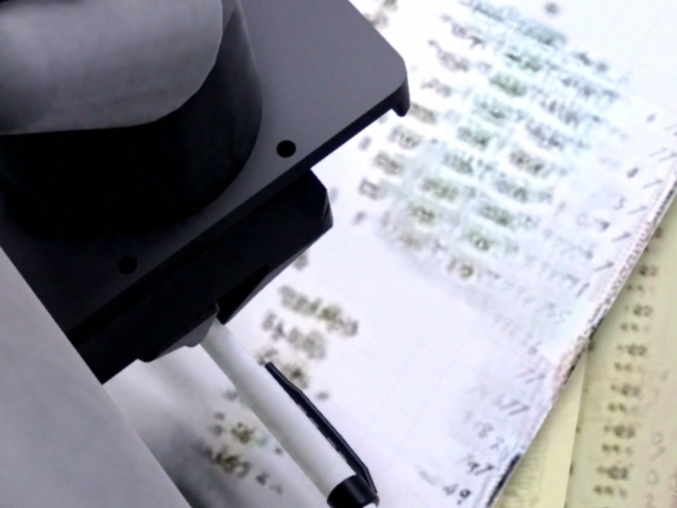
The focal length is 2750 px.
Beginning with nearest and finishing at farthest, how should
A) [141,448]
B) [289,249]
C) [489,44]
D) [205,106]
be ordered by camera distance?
1. [141,448]
2. [205,106]
3. [289,249]
4. [489,44]

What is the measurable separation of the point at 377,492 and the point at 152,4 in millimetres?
181

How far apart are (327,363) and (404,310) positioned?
23mm

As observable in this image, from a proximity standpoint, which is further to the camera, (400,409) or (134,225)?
(400,409)

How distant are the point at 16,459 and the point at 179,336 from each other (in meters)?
0.225

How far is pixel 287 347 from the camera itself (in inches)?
26.54

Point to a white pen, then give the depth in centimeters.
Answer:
(221, 353), 64.5 centimeters

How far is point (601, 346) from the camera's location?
675 mm

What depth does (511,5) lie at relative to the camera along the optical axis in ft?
2.327

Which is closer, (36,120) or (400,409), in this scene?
(36,120)

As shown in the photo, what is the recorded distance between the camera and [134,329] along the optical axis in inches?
22.09

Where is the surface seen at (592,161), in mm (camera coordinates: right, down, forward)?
(64, -23, 689)

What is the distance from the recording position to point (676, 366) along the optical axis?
0.671 metres

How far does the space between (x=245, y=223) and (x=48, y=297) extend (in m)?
0.046

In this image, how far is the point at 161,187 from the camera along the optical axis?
1.757 ft

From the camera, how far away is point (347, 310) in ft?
2.221

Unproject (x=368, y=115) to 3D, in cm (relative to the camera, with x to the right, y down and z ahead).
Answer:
(0.6, -2.8, 55.9)

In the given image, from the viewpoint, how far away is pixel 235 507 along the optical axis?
65.8 centimetres
